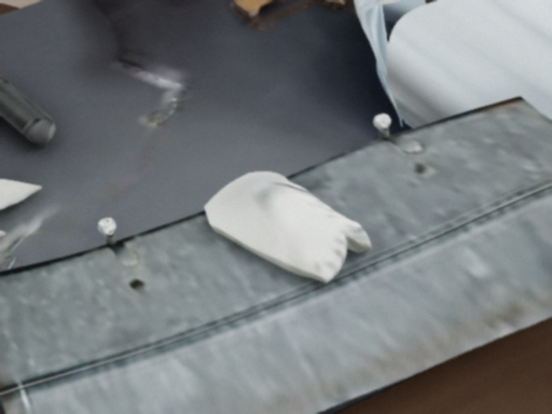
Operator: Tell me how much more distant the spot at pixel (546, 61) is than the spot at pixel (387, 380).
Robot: 93 millimetres
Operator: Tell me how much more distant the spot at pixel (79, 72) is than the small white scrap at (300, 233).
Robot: 224 millimetres
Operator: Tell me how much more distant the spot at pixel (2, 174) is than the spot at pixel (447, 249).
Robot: 163 millimetres
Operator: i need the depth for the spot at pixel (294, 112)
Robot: 749 millimetres
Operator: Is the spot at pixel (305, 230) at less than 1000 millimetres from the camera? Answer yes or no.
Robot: yes
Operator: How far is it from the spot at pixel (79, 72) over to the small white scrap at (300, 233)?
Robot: 267 millimetres
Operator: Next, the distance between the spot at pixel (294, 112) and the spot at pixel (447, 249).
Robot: 192 millimetres
